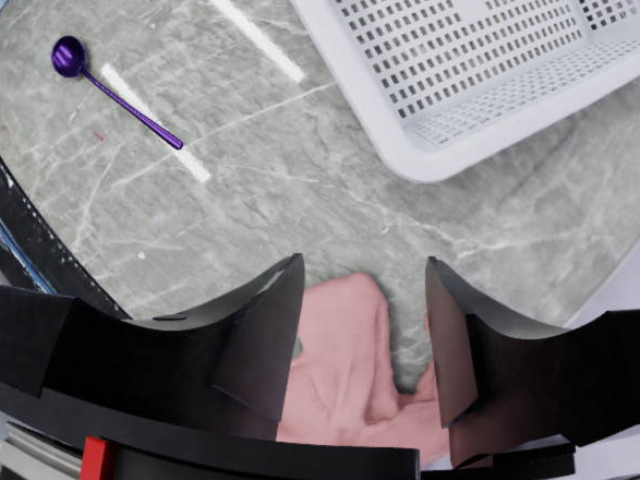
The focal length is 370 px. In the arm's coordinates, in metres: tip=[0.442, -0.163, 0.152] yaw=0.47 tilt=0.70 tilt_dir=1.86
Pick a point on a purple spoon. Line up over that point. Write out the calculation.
Purple spoon: at (69, 48)
Going straight down, the gripper lands at: (339, 190)
Gap right in the image ≈ -0.311 m
Gap up in the image ≈ 0.177 m
Image right, in the arm's axes = (cos(yaw), sin(yaw)) = (cos(0.47), sin(0.47)) = (0.892, 0.453)
Image up, in the arm's axes = (-sin(yaw), cos(yaw)) = (-0.453, 0.892)
Move = gap right × image right + gap up × image up = -0.311 × (0.892, 0.453) + 0.177 × (-0.453, 0.892) = (-0.358, 0.017) m
Goal = tip + move = (0.442, -0.163) + (-0.358, 0.017) = (0.084, -0.146) m
Distance to move = √((-0.358)² + 0.017²) = 0.358 m
Already lined up (within 0.02 m)? 0.358 ≥ 0.02, so no
